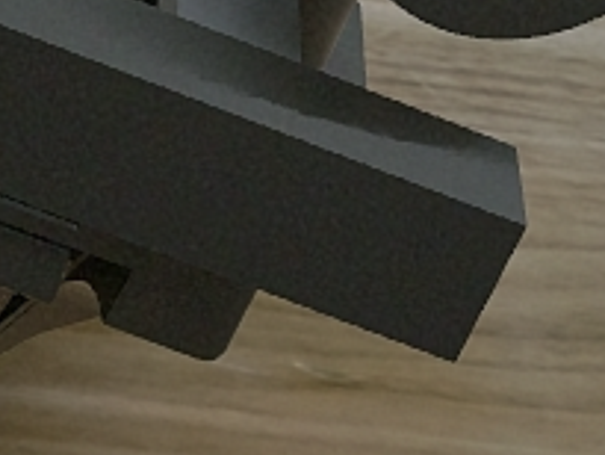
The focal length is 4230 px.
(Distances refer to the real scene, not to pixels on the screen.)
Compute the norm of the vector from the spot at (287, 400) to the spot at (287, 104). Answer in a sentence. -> The actual distance between the spot at (287, 400) and the spot at (287, 104) is close to 7.9 inches.
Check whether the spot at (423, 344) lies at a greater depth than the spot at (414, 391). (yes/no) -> No
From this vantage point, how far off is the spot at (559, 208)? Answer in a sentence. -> The distance between the lens and the spot at (559, 208) is 33.3 inches.
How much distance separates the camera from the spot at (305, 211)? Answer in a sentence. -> Along the camera's viewing axis, the spot at (305, 211) is 24.1 inches out.
